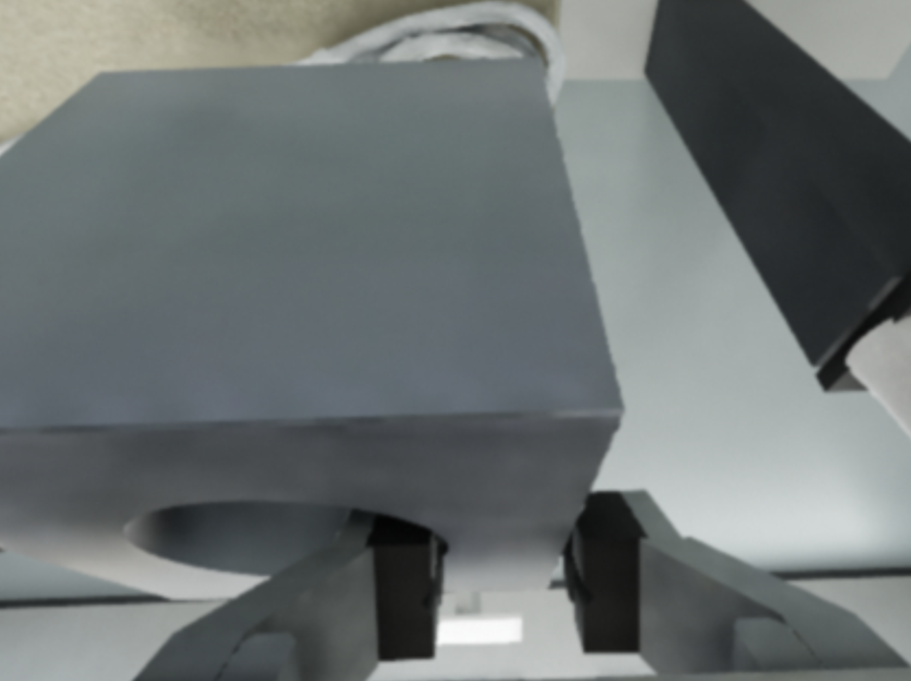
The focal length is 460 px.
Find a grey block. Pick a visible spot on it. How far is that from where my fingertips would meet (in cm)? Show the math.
Where the fingertips would meet: pixel (502, 528), depth ≈ 8.5 cm
Grey block: pixel (398, 260), depth ≈ 5.5 cm
Forward = object depth - fingertip depth = 5.5 - 8.5 = -3.0 cm
Right of the fingertips ≈ -1.4 cm
Down from the fingertips ≈ -4.6 cm
Total distance = sqrt(forward^2 + right^2 + down^2) = sqrt((-3.0)^2 + (-1.4)^2 + (-4.6)^2) = 5.7 cm
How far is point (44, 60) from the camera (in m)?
0.207
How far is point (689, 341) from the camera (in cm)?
175.9
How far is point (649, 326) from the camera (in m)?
1.681
